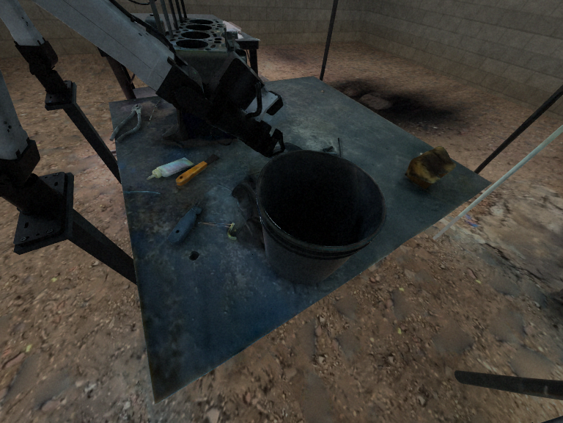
<question>Is the brown yellow sponge at (436, 167) more in the foreground than the slip joint pliers at (138, 110)? (yes/no)</question>
<answer>yes</answer>
<question>Where along the depth axis is the point at (226, 77), counting from the camera?</question>
<answer>336 mm</answer>
<question>ok so the white squeeze bottle at (181, 165) and the black bucket at (329, 217), which one is further away from the camera in this shot</question>
<answer>the white squeeze bottle</answer>
<question>If I'm looking through this camera, how far away is the point at (324, 244)?</question>
<answer>431 mm</answer>
<question>Which is the more faraway one, the point at (97, 7) or the blue-grey tapered bar at (190, 221)?</question>
<answer>the blue-grey tapered bar at (190, 221)</answer>
